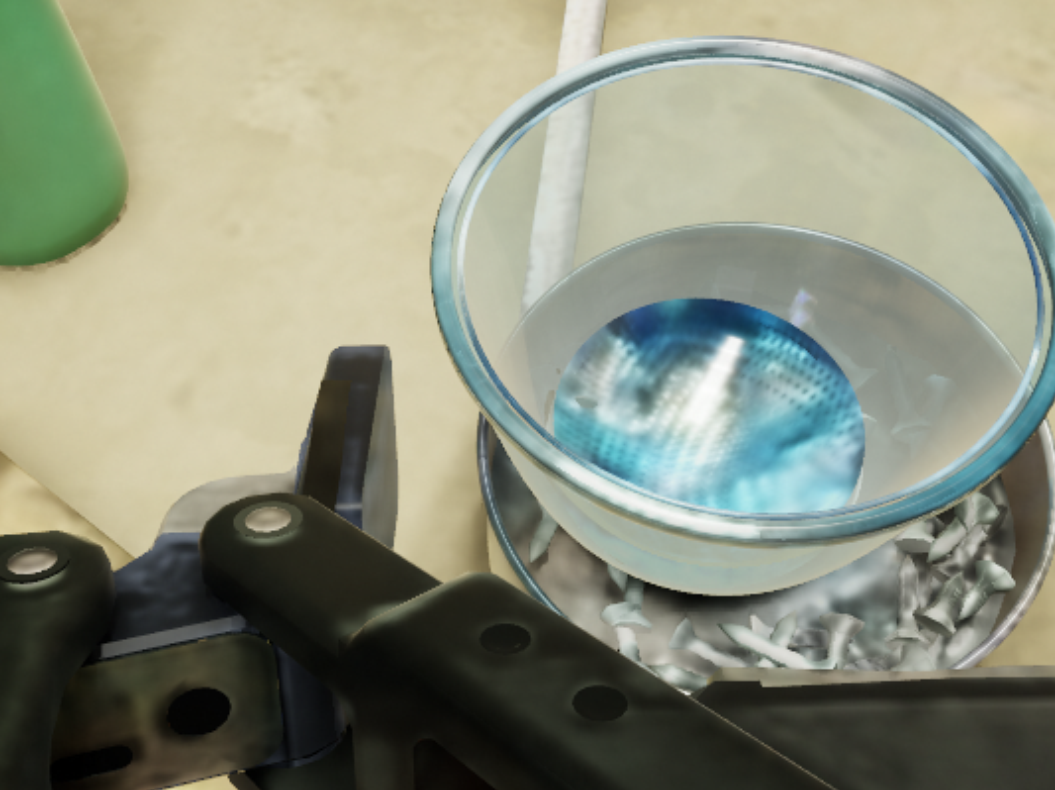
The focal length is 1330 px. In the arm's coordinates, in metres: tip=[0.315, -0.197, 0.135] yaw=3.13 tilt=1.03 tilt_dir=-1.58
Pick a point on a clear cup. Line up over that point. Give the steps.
Clear cup: at (689, 260)
Where the gripper would land: (700, 512)
Gap right in the picture ≈ 0.001 m
Gap up in the picture ≈ 0.039 m
Picture right, in the arm's axes = (cos(yaw), sin(yaw)) = (cos(3.13), sin(3.13)) = (-1.000, 0.012)
Picture up, in the arm's axes = (-sin(yaw), cos(yaw)) = (-0.012, -1.000)
Move = gap right × picture right + gap up × picture up = 0.001 × (-1.000, 0.012) + 0.039 × (-0.012, -1.000) = (-0.001, -0.039) m
Goal = tip + move = (0.315, -0.197) + (-0.001, -0.039) = (0.314, -0.236) m
Distance to move = √((-0.001)² + (-0.039)²) = 0.039 m
Already lined up (within 0.02 m)? 0.039 ≥ 0.02, so no
